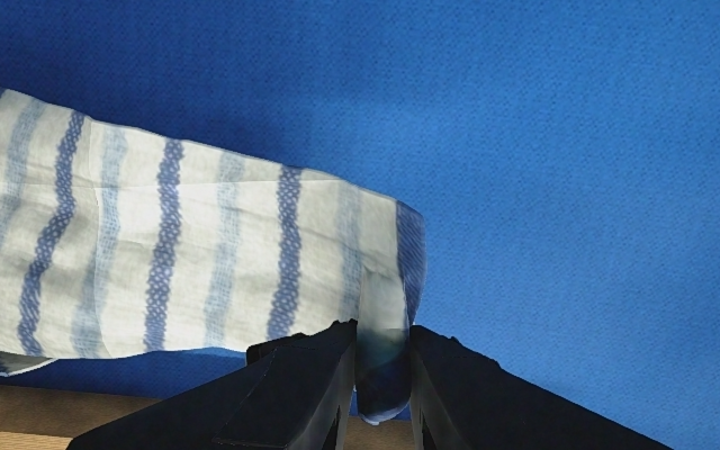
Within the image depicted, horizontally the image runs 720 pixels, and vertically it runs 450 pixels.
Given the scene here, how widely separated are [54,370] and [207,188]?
0.149 meters

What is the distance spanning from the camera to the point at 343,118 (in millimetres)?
244

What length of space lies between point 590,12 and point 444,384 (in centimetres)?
14.1

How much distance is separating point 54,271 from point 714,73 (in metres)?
0.182

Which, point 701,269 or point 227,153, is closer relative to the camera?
point 227,153

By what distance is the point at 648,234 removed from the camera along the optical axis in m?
0.250

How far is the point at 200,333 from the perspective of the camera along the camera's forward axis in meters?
0.189

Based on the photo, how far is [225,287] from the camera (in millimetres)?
184

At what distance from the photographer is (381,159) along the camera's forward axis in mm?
248

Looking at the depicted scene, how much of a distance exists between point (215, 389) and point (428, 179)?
0.146 m

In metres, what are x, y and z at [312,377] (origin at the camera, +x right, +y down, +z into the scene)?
(-0.007, 0.023, 0.122)

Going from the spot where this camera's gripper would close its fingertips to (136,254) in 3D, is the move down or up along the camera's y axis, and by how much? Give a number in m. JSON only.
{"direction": "up", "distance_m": 0.019}

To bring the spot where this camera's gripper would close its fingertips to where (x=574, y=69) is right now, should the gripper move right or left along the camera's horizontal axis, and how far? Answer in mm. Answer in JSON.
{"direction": "right", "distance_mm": 56}

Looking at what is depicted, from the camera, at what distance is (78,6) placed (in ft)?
0.780

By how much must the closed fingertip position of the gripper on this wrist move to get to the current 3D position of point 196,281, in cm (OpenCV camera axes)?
(-4.1, -1.3, 2.1)

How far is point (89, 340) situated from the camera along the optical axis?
0.620 ft

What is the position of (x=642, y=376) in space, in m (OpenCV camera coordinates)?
(0.094, 0.050, 0.271)

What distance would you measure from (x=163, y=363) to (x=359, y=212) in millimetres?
147

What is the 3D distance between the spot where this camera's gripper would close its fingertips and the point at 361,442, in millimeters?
121

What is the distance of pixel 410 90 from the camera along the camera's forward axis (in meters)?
0.238

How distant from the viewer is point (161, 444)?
92 millimetres

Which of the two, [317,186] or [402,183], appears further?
[402,183]

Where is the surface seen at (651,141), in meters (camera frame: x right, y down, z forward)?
(0.085, -0.024, 0.237)

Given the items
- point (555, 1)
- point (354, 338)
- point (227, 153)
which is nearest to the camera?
point (354, 338)

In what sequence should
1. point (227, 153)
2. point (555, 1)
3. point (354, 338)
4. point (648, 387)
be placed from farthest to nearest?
1. point (648, 387)
2. point (555, 1)
3. point (227, 153)
4. point (354, 338)

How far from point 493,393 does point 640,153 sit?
0.145 metres

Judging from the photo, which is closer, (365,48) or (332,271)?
(332,271)
